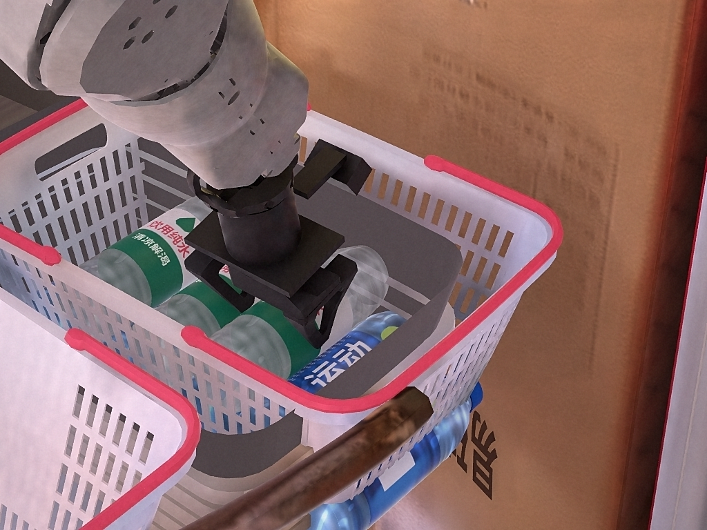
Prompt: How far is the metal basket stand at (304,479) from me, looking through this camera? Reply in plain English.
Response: Roughly 3.7 feet from the viewpoint.

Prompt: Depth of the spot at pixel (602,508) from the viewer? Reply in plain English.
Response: Depth: 5.2 feet.

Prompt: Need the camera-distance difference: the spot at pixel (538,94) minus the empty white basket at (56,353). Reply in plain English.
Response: My estimate is 0.7 feet.

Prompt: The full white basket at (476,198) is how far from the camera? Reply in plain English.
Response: Somewhere near 4.6 feet.

